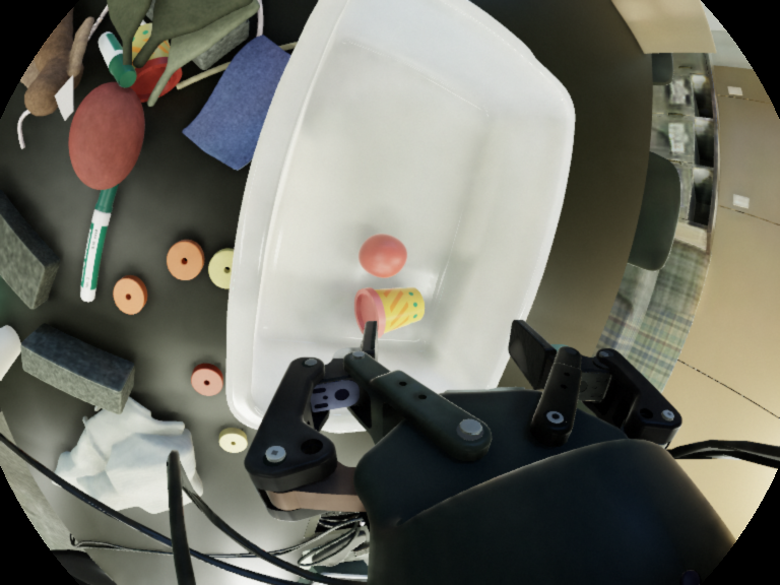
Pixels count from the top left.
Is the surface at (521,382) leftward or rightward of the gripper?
right
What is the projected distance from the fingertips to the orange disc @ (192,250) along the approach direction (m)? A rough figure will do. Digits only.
0.05
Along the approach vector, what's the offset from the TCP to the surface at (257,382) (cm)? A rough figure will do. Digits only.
2
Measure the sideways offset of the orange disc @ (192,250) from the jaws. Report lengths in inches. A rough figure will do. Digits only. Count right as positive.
-8
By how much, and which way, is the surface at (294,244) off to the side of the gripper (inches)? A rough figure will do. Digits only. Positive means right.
-5
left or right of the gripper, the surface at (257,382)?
left
